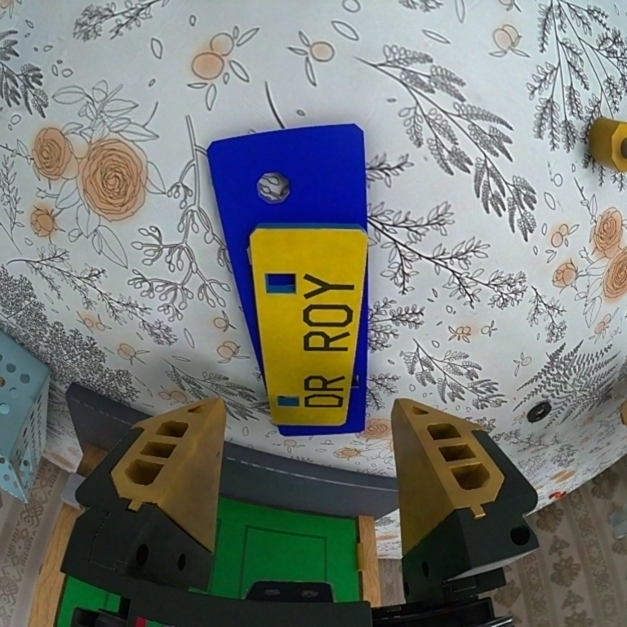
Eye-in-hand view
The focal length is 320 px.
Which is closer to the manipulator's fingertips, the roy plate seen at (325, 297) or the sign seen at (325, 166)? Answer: roy plate
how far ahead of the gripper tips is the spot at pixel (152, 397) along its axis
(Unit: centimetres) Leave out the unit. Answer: 4.9
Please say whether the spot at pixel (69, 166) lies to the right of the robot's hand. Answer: no
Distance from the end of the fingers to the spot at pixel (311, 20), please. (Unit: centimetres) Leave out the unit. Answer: 14.9
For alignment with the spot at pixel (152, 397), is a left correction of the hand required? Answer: yes
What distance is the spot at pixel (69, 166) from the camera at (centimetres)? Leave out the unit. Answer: 10.7
